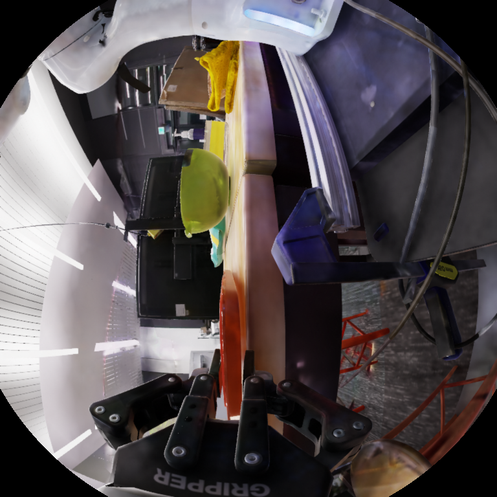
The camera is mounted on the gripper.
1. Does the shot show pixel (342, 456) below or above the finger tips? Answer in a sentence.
In the shot, pixel (342, 456) is below the finger tips.
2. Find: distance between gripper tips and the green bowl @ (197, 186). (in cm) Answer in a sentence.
Distance from the claw tips to the green bowl is estimated at 27.6 cm.
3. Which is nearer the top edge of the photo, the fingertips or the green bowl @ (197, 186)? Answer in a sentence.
The green bowl @ (197, 186) is nearer the top of the photo than the fingertips.
